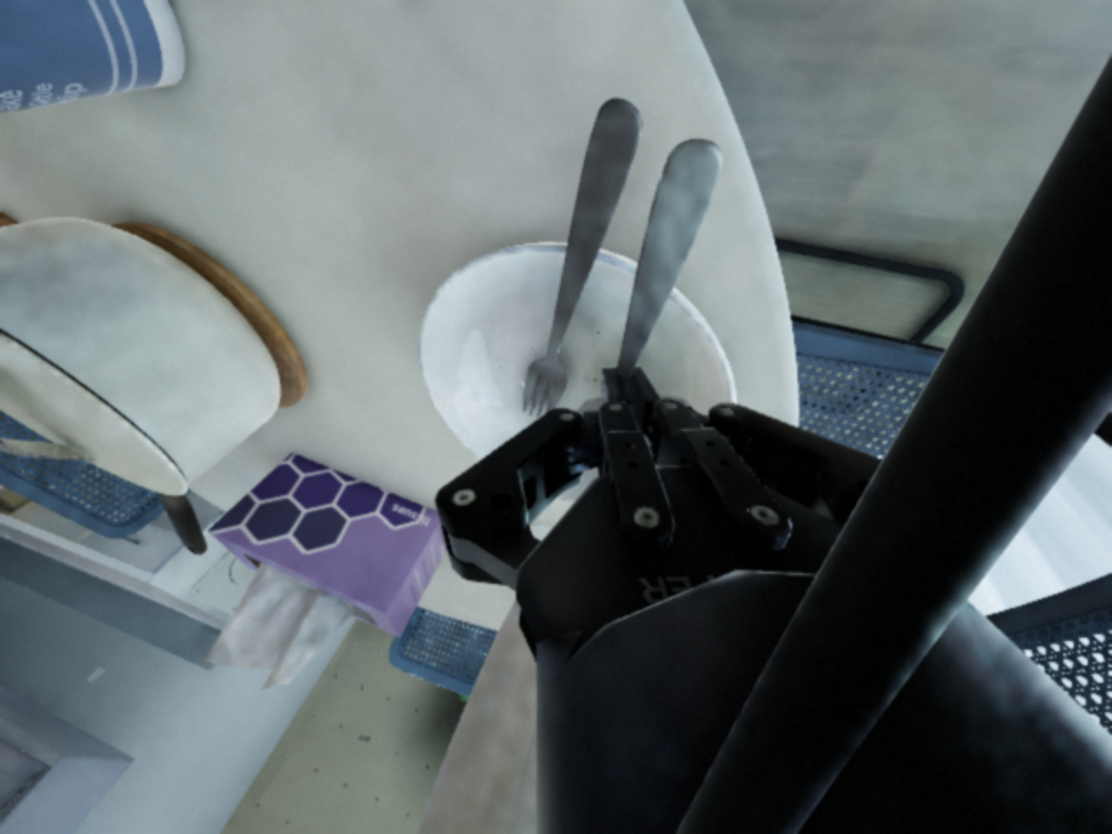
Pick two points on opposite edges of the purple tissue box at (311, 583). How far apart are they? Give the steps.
Real span ≈ 23.0 cm
Opposite edges: (231, 551), (406, 623)
Span in pixels = sqrt((406 - 231)^2 + (623 - 551)^2) = 189 px
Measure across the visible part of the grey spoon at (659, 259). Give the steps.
Real span ≈ 1.4 cm
Opposite edges: (639, 253), (682, 267)
Span in pixels = sqrt((682 - 639)^2 + (267 - 253)^2) = 45 px
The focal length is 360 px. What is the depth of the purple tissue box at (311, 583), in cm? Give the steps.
Distance = focal length * real span / span in pixels = 360 * 23.0 / 189 = 43.8 cm
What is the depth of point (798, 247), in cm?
78.7
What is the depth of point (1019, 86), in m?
0.578
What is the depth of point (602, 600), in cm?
6.9
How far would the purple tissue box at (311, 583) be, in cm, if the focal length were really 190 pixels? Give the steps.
Distance = focal length * real span / span in pixels = 190 * 23.0 / 189 = 23.1 cm
